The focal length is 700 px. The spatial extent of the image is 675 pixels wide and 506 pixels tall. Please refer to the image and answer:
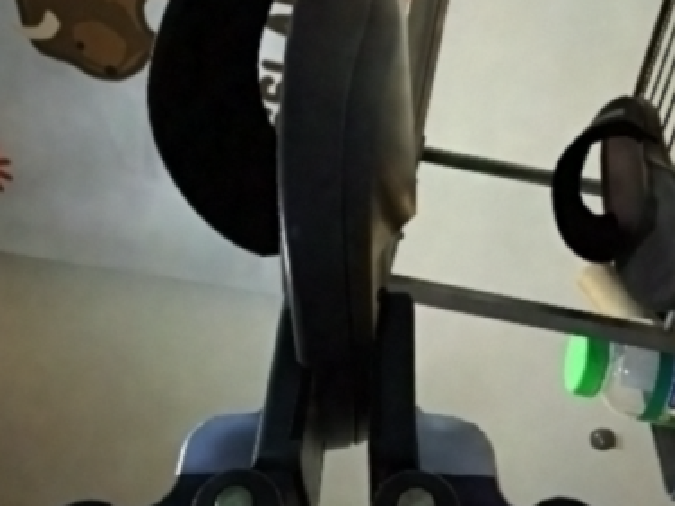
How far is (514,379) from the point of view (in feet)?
4.554

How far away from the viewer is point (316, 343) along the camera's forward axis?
4.44 inches

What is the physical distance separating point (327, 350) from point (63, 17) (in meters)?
1.232

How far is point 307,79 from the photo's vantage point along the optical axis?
13.2 centimetres

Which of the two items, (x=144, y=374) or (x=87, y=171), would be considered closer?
(x=87, y=171)

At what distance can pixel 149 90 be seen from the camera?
0.823ft

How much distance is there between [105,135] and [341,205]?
1252 millimetres

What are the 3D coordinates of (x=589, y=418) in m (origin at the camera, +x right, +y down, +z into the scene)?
(0.520, 0.342, 1.401)

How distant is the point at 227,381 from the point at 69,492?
0.596m

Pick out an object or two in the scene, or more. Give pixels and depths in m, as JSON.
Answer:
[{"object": "shoe rack", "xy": [648, 334], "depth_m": 0.465}, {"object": "black slide", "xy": [205, 65], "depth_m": 0.267}]

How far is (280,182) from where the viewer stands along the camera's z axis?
115mm

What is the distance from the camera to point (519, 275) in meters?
1.272

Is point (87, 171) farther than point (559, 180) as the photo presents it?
Yes

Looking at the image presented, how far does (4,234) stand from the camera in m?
1.436

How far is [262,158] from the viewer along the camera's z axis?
0.305 meters

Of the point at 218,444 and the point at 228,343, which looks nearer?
the point at 218,444

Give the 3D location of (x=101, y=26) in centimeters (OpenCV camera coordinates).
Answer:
(-37.9, -36.9, 118.7)

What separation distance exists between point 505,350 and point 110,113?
0.847 metres
